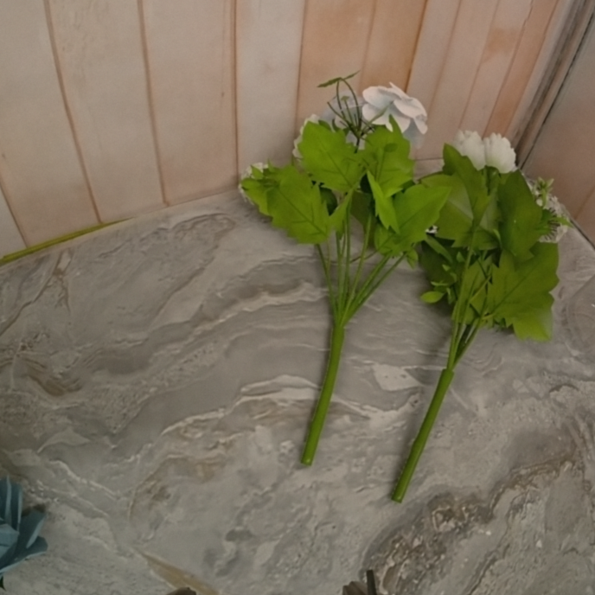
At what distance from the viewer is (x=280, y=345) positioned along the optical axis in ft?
0.836

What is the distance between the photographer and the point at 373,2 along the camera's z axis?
0.951 feet

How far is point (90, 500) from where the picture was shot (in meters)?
0.174

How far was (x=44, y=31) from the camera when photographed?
0.625 feet

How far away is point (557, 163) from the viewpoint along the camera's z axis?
0.496 meters

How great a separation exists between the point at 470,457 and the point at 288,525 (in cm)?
12.8

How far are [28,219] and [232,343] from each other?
0.772 ft

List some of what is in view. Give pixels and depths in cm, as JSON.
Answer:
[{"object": "mixed flower bouquet", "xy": [502, 211], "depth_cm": 25.5}]

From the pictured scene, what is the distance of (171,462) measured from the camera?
0.647 feet

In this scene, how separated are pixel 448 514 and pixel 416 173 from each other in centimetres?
36.0

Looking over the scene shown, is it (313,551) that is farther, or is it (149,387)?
(149,387)

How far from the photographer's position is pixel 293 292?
0.284 m

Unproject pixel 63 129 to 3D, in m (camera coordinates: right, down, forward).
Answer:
(-0.190, -0.147, 0.255)

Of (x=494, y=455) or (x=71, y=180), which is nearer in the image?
(x=494, y=455)

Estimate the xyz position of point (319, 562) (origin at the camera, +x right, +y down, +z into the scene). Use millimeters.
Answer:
(14, 144, 172)

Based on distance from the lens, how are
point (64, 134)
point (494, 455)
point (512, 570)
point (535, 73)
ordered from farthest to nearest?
point (535, 73) > point (64, 134) > point (494, 455) > point (512, 570)

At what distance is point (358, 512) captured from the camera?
0.630 ft

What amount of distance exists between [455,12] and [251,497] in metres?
0.501
